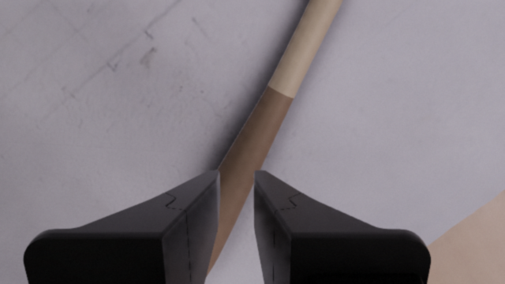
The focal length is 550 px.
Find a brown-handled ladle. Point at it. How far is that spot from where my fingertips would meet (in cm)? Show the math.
Where the fingertips would meet: at (237, 180), depth: about 18.6 cm
Brown-handled ladle: at (287, 84), depth: about 26.3 cm
Forward = object depth - fingertip depth = 26.3 - 18.6 = 7.7 cm
Right of the fingertips: about 2.2 cm
Down from the fingertips: about -4.0 cm
Total distance = sqrt(forward^2 + right^2 + down^2) = sqrt(7.7^2 + 2.2^2 + (-4.0)^2) = 9.0 cm
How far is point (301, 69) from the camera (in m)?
0.26
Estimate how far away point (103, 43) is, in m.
0.26
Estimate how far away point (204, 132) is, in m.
0.28
